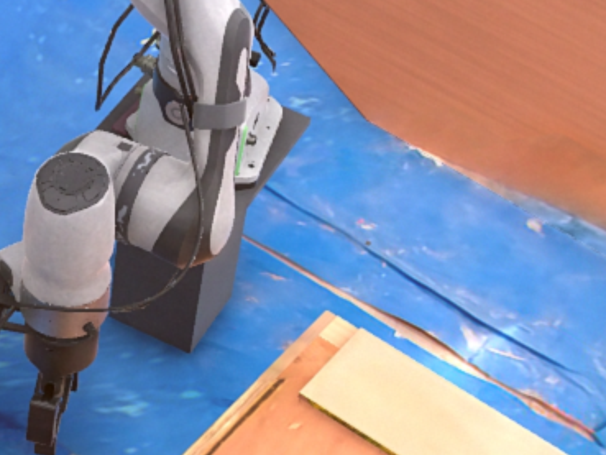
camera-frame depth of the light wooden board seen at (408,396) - 2.11 metres.
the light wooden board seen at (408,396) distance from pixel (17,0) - 1.25 metres.
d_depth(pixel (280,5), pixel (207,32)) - 1.42 metres.
